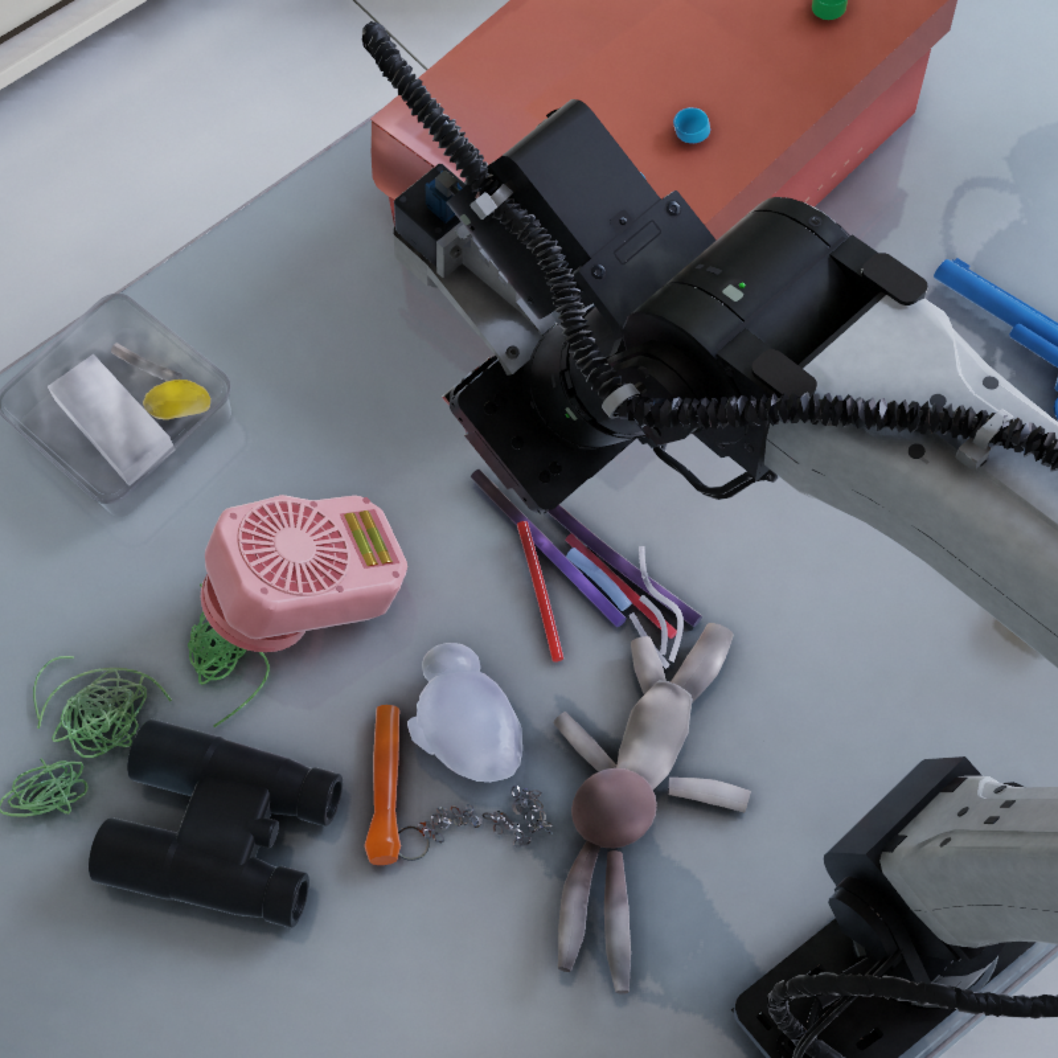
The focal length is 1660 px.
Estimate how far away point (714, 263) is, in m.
0.557
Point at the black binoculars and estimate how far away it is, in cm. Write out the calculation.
Pixel: (204, 841)
Edges: (190, 904), (240, 743)
Apparent span = √((240 - 190)² + (904 - 743)²) = 169 px
Actual span ≈ 9.5 cm
Distance = focal length · actual span / apparent span = 1660 · 9.5 / 169 = 93.3 cm
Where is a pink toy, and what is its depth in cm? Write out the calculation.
Pixel: (281, 589)
Edges: (201, 597), (392, 531)
Apparent span = √((392 - 201)² + (597 - 531)²) = 202 px
Actual span ≈ 12.2 cm
Distance = focal length · actual span / apparent span = 1660 · 12.2 / 202 = 100.3 cm
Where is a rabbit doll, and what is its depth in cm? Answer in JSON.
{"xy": [610, 795], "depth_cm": 90.6}
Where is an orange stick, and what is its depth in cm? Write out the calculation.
Pixel: (385, 761)
Edges: (382, 705), (382, 864)
Apparent span = 864 - 705 = 159 px
Actual span ≈ 9.4 cm
Distance = focal length · actual span / apparent span = 1660 · 9.4 / 159 = 98.1 cm
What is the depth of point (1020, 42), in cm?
113.8
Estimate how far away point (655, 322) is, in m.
0.554
